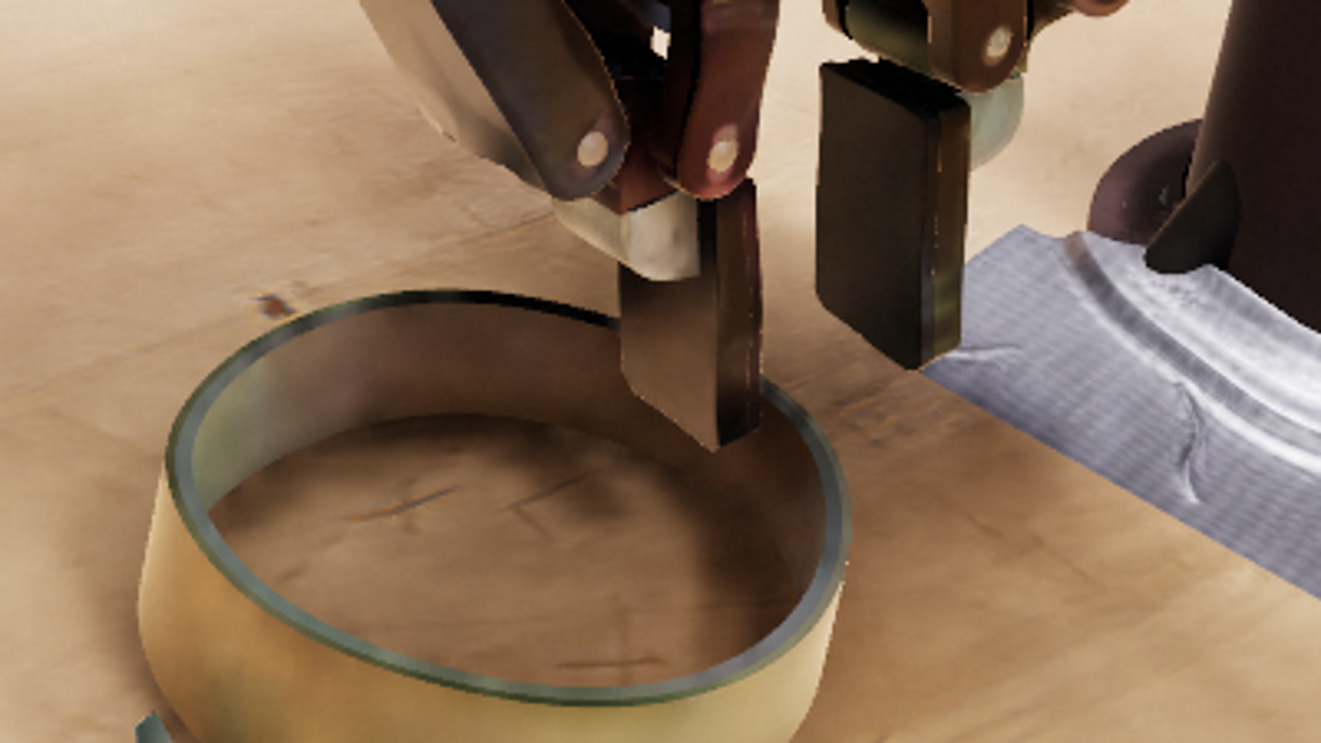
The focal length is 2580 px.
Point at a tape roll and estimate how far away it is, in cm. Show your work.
Location: (364, 705)
Endpoints: (155, 501), (828, 636)
Apparent size = sqrt((828 - 155)**2 + (636 - 501)**2) = 686 px
True size ~ 7.8 cm
Depth = focal length * true size / apparent size = 2580 * 7.8 / 686 = 29.3 cm
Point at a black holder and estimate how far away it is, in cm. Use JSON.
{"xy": [1226, 345], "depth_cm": 38.7}
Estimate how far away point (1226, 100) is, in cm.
39.5
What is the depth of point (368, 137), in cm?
42.0
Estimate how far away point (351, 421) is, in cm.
35.1
